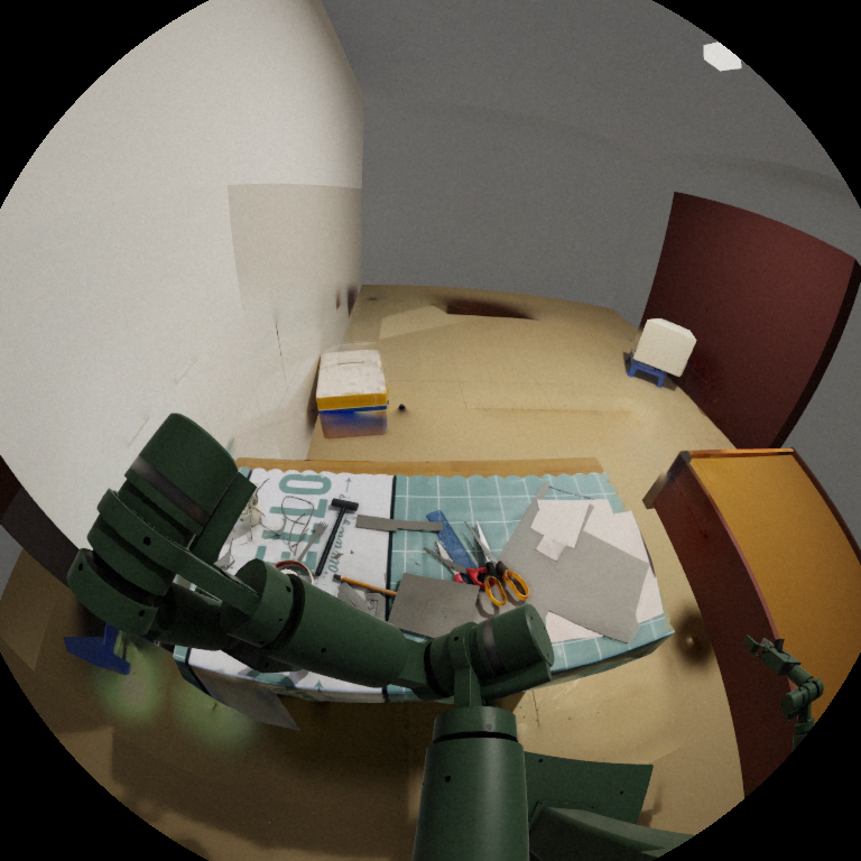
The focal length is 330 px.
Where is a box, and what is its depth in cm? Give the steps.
Location: (368, 417)
Edge pixels: (320, 421), (387, 415)
Size in pixels = √((387 − 320)² + (421 − 415)²) = 67 px
Physical size ≈ 39.4 cm
Distance from the camera = focal length × physical size / size in pixels = 330 × 39.4 / 67 = 194.1 cm
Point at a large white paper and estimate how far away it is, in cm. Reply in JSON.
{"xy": [645, 605], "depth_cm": 45.6}
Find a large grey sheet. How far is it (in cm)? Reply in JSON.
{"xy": [603, 572], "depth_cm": 51.5}
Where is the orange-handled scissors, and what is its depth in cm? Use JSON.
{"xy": [501, 568], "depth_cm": 51.0}
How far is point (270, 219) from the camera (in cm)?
104.4
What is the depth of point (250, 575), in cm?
17.6
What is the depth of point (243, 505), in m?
0.177
